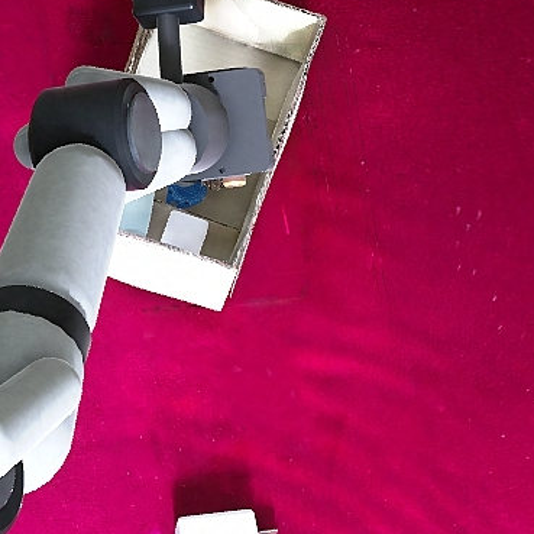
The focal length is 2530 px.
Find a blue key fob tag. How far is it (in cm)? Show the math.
Pixel: (172, 194)
Edges: (166, 198), (206, 193)
Apparent size = √((206 − 166)² + (198 − 193)²) = 40 px
Physical size ≈ 2.8 cm
Depth = focal length × physical size / apparent size = 2530 × 2.8 / 40 = 177.1 cm
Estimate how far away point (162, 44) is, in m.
1.56
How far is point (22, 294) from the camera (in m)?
1.30
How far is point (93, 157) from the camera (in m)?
1.39
